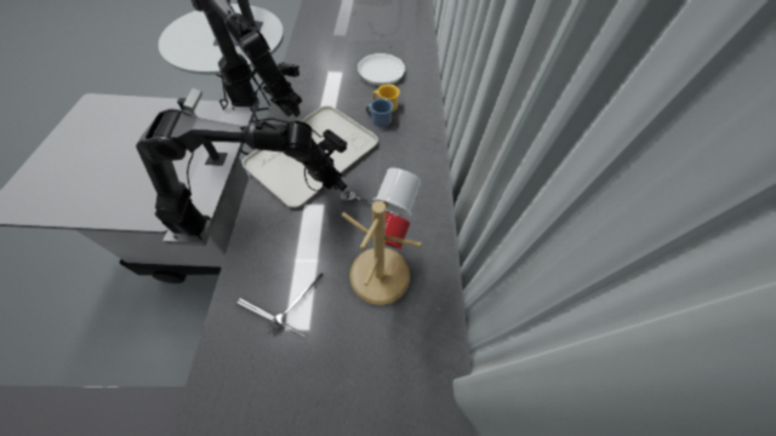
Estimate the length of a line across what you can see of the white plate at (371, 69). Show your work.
Physical size: about 18.2 cm
Edges: (357, 69), (404, 69)
Size in pixels = 404 - 357 = 47 px
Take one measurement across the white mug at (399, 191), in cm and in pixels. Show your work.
Physical size: about 6.4 cm
Edges: (381, 185), (415, 196)
Size in pixels = sqrt((415 - 381)^2 + (196 - 185)^2) = 36 px
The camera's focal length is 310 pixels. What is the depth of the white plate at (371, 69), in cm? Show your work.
Distance = focal length * physical size / size in pixels = 310 * 18.2 / 47 = 120.0 cm
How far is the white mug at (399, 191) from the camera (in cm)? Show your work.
Distance = focal length * physical size / size in pixels = 310 * 6.4 / 36 = 55.1 cm
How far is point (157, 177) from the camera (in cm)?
73.3
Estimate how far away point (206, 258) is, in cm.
133.2
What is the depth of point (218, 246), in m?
1.245
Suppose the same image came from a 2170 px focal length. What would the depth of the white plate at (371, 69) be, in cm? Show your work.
Distance = focal length * physical size / size in pixels = 2170 * 18.2 / 47 = 840.3 cm
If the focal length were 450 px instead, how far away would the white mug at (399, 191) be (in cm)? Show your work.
Distance = focal length * physical size / size in pixels = 450 * 6.4 / 36 = 80.0 cm
